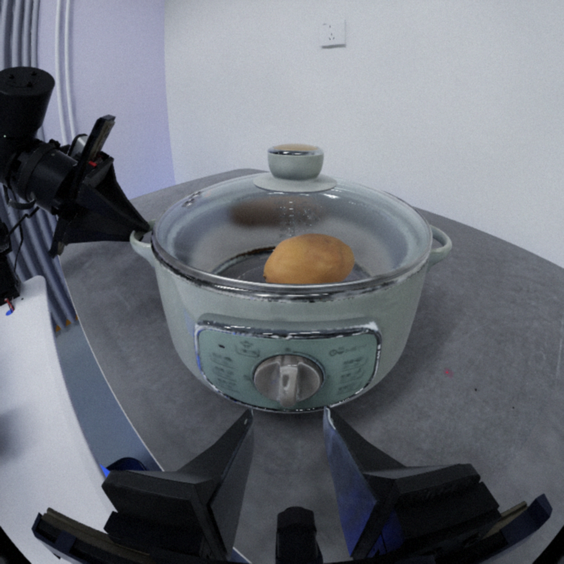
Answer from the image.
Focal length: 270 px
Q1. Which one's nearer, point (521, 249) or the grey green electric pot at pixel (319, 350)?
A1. grey green electric pot at pixel (319, 350)

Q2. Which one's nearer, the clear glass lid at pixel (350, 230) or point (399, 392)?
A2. clear glass lid at pixel (350, 230)

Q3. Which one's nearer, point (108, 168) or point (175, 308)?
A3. point (175, 308)

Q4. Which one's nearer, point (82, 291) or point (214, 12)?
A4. point (82, 291)

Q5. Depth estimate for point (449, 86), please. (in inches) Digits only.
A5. 18.1

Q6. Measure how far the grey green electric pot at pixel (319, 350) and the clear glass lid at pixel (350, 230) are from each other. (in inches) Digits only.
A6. 2.9

